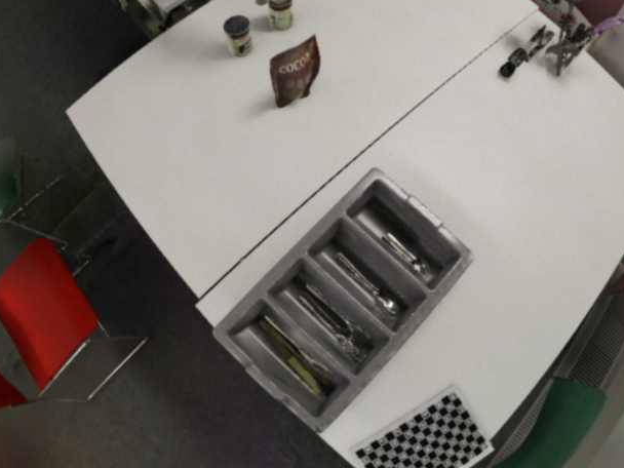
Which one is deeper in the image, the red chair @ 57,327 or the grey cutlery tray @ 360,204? The red chair.
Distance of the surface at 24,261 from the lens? 128.4 centimeters.
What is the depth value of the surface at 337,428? 88.9 centimeters.
